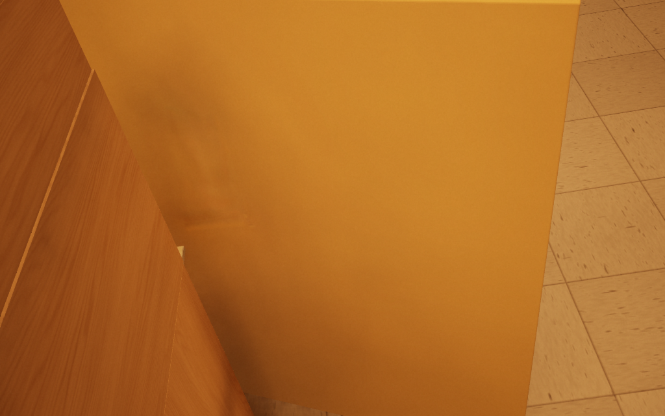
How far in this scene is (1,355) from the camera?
421 mm

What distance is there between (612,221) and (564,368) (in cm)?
47.8

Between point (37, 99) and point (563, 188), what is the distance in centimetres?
155.1

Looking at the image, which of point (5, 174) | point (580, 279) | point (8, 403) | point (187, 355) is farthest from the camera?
point (580, 279)

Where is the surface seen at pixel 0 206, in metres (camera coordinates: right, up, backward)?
(-0.233, 0.001, -0.452)

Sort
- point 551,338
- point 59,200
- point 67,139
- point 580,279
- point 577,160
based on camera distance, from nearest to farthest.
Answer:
1. point 59,200
2. point 67,139
3. point 551,338
4. point 580,279
5. point 577,160

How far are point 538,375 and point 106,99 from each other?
43.89 inches

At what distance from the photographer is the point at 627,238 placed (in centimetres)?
164.2

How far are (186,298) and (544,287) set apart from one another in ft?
3.33

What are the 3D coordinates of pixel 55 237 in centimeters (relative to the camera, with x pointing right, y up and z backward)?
(-22.3, -2.4, -51.8)

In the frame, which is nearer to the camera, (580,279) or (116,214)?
(116,214)

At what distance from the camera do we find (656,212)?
5.543ft

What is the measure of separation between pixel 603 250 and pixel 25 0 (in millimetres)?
1467

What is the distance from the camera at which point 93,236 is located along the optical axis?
0.59 meters

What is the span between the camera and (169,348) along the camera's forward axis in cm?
75.2

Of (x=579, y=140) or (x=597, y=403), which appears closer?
(x=597, y=403)

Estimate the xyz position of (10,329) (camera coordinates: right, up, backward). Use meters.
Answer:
(-0.218, -0.082, -0.435)

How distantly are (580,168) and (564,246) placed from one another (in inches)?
12.17

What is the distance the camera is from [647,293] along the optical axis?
1518 millimetres

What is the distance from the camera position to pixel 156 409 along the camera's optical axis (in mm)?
679

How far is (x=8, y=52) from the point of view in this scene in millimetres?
495

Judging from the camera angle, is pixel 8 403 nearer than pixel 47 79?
Yes

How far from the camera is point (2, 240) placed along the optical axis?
1.470 feet
